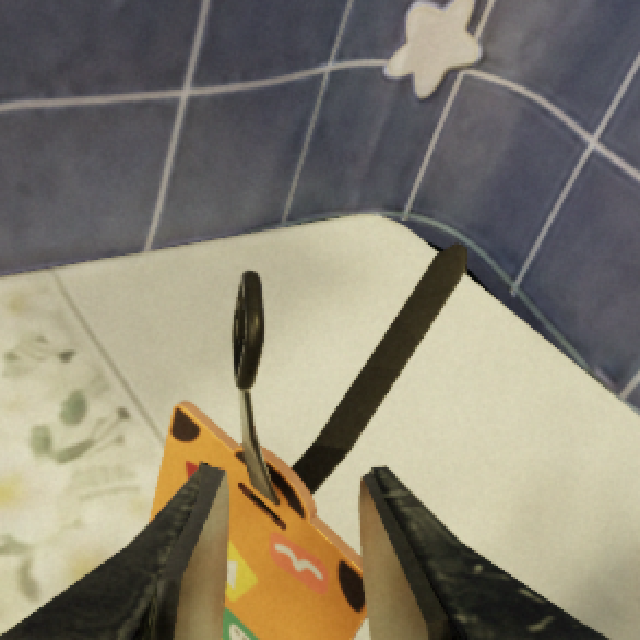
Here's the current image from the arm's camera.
To center on the point at (239, 588), the arm must translate left.
The gap from the gripper tips to the point at (261, 464) is around 0.7 in.
